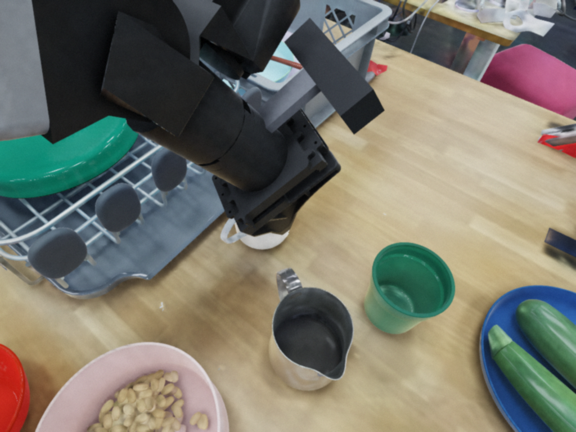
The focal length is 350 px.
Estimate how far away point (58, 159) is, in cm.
37.0
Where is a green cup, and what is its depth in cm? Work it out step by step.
Location: (392, 298)
Opposite edges: (364, 306), (445, 263)
Apparent size = sqrt((445 - 364)**2 + (306 - 263)**2) = 92 px
Physical size ~ 9.3 cm
Distance from the camera = focal length * physical size / apparent size = 350 * 9.3 / 92 = 35.4 cm
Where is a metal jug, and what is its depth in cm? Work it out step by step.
Location: (305, 313)
Opposite edges: (306, 390), (316, 287)
Apparent size = sqrt((316 - 306)**2 + (390 - 287)**2) = 103 px
Physical size ~ 9.8 cm
Distance from the camera = focal length * physical size / apparent size = 350 * 9.8 / 103 = 33.3 cm
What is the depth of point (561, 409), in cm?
29.4
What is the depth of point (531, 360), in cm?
32.5
